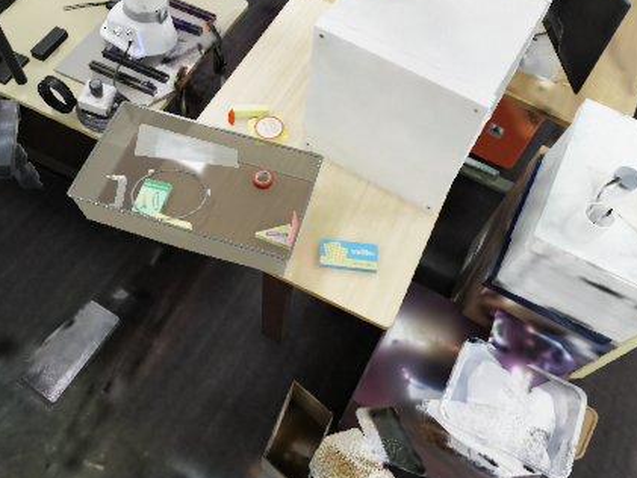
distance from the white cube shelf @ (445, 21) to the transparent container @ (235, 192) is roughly 0.63 metres
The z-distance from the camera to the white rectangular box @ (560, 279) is 1.40 metres.
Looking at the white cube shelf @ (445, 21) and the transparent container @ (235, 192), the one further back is the transparent container.
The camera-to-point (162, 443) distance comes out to 1.99 metres.
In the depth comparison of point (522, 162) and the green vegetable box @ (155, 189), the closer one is the green vegetable box @ (155, 189).
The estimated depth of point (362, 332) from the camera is 2.23 metres.
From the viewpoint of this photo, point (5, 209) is 2.33 metres away.
